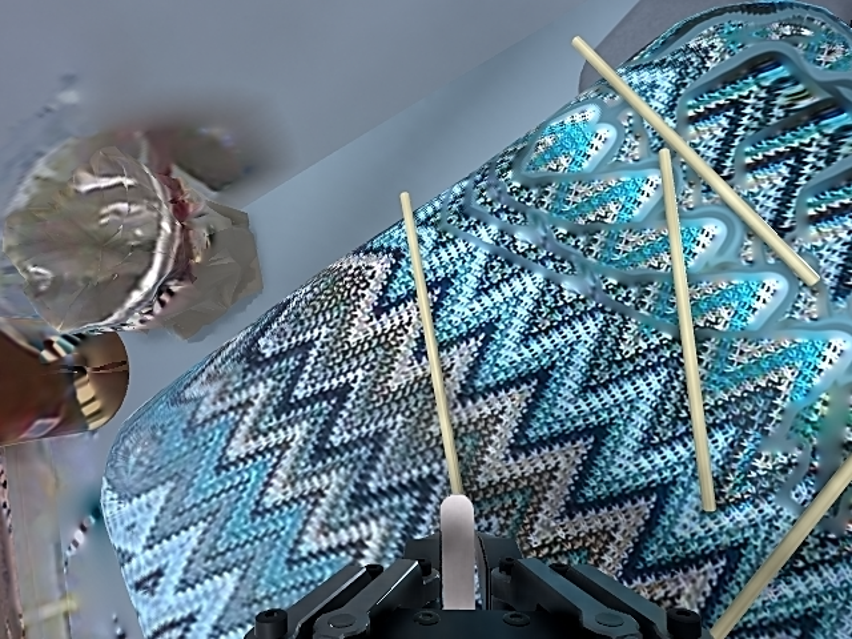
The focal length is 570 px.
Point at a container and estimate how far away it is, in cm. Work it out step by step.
Pixel: (85, 268)
Edge pixels: (39, 315), (210, 198)
Apparent span = √((210 − 39)² + (315 − 198)²) = 207 px
Actual span ≈ 28.6 cm
Distance from the camera = focal length × actual span / apparent span = 570 × 28.6 / 207 = 78.8 cm
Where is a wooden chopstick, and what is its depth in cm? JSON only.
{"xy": [771, 562], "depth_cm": 27.4}
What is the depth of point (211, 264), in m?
0.824
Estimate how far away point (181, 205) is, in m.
0.768
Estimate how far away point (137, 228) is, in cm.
72.6
